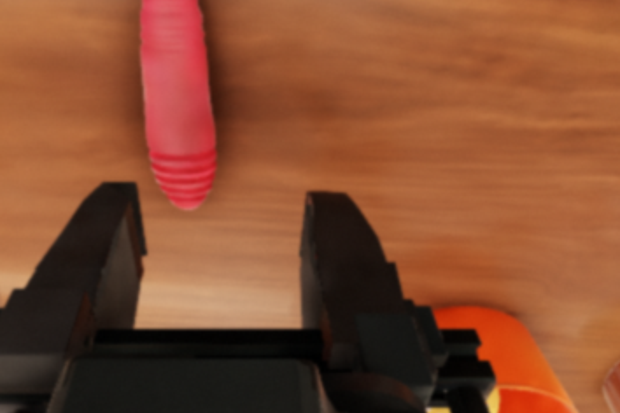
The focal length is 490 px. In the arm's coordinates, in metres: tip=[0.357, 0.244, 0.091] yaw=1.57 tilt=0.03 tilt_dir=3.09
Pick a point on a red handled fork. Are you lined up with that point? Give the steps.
Red handled fork: at (169, 84)
Going straight down, the gripper lands at: (227, 113)
Error right in the image: about -0.016 m
Error up in the image: about 0.019 m
Image right, in the arm's axes = (cos(yaw), sin(yaw)) = (cos(1.57), sin(1.57)) = (0.001, 1.000)
Image up, in the arm's axes = (-sin(yaw), cos(yaw)) = (-1.000, 0.001)
Move = error right * image right + error up * image up = -0.016 * (0.001, 1.000) + 0.019 * (-1.000, 0.001) = (-0.019, -0.016) m
New position = tip + move = (0.357, 0.244) + (-0.019, -0.016) = (0.338, 0.228) m
Length of the move = sqrt((-0.019)^2 + (-0.016)^2) = 0.025 m
Lined up (within 0.02 m)? 0.025 >= 0.02, so no
